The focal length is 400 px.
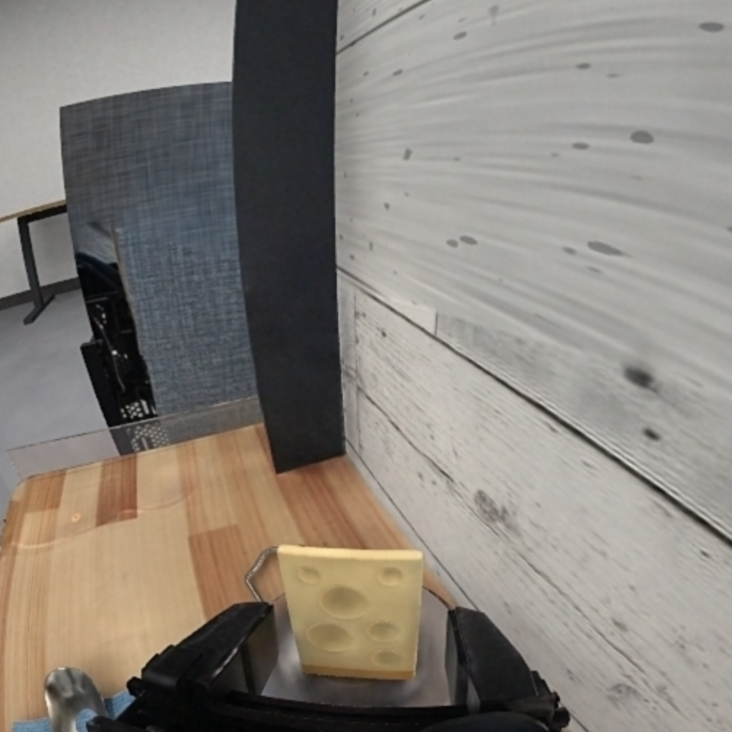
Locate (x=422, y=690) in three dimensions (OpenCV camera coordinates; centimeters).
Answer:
(1.6, 10.8, 10.3)

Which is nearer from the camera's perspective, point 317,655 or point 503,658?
point 503,658

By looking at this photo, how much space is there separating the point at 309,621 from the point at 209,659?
0.034 metres

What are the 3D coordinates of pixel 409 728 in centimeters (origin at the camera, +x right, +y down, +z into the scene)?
(0.7, 7.4, 5.9)

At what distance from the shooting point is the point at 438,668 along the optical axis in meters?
0.110

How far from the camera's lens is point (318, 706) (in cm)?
6.6

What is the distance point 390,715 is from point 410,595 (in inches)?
1.34

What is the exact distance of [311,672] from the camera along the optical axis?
105mm

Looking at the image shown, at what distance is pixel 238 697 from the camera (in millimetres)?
67

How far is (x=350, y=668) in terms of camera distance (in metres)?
0.103

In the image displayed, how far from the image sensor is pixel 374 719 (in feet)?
0.210

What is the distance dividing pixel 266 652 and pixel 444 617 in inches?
2.80

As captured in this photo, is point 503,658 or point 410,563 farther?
point 410,563

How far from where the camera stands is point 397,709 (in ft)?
0.215

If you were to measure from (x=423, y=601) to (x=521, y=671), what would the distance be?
0.078 m

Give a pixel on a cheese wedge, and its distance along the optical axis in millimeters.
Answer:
(363, 597), 96 millimeters

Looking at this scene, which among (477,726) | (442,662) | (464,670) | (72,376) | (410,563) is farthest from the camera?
(72,376)

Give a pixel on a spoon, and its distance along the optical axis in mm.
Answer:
[79, 674], 100 mm

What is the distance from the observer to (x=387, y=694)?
0.101m
